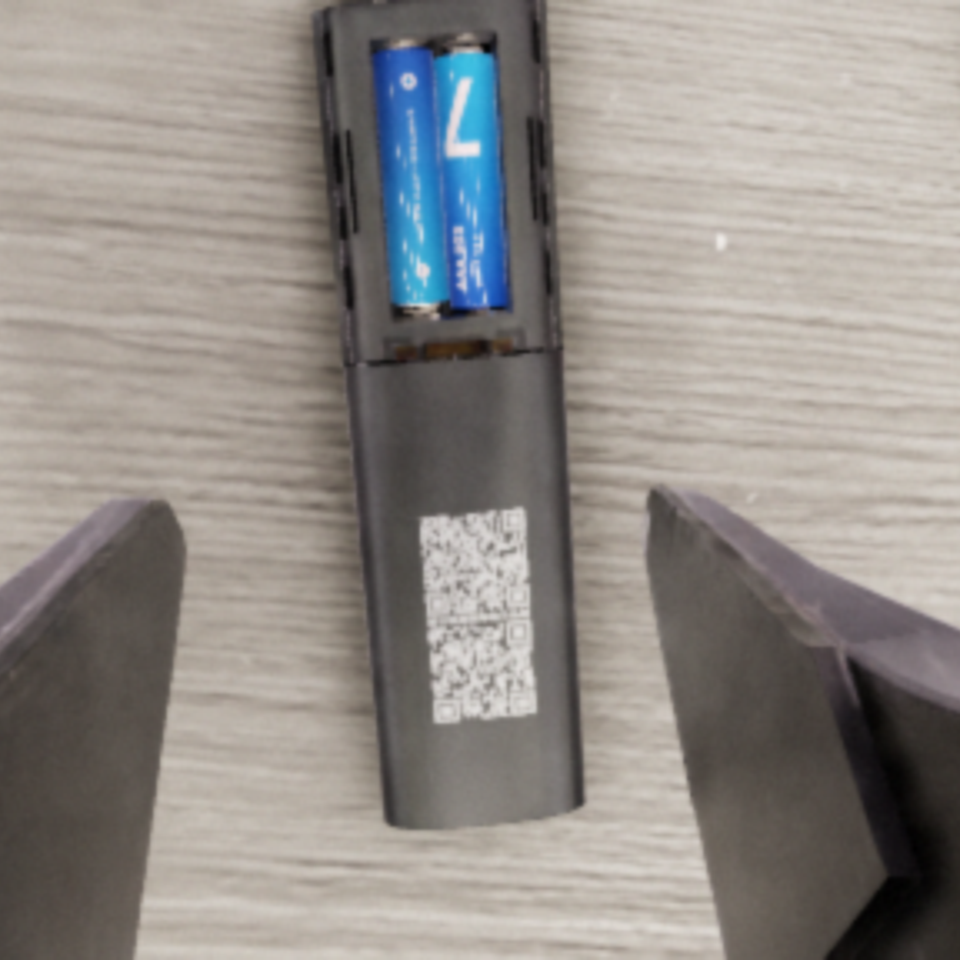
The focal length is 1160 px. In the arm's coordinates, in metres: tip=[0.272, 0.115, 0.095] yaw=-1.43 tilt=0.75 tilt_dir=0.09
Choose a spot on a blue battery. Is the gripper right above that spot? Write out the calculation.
Blue battery: at (418, 241)
Where the gripper would land: (394, 406)
Offset right in the image ≈ 0.005 m
Offset up in the image ≈ 0.029 m
Image right, in the arm's axes = (cos(yaw), sin(yaw)) = (cos(-1.43), sin(-1.43)) = (0.140, -0.990)
Image up, in the arm's axes = (-sin(yaw), cos(yaw)) = (0.990, 0.140)
Move = offset right × image right + offset up × image up = 0.005 × (0.140, -0.990) + 0.029 × (0.990, 0.140) = (0.029, -0.001) m
Goal = tip + move = (0.272, 0.115) + (0.029, -0.001) = (0.301, 0.114) m
Length of the move = √(0.029² + (-0.001)²) = 0.029 m
Lined up (within 0.02 m)? 0.029 ≥ 0.02, so no
